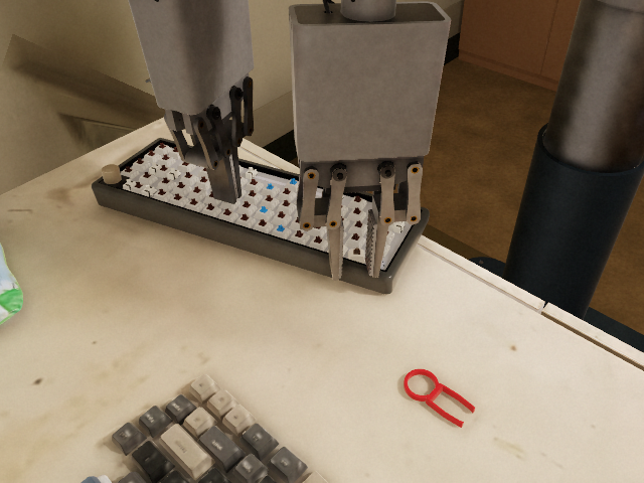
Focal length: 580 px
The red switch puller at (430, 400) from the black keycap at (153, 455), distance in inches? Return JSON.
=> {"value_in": 7.7}
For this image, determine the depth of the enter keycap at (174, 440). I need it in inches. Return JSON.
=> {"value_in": 15.8}
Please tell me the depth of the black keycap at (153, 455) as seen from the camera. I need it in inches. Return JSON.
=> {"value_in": 15.5}
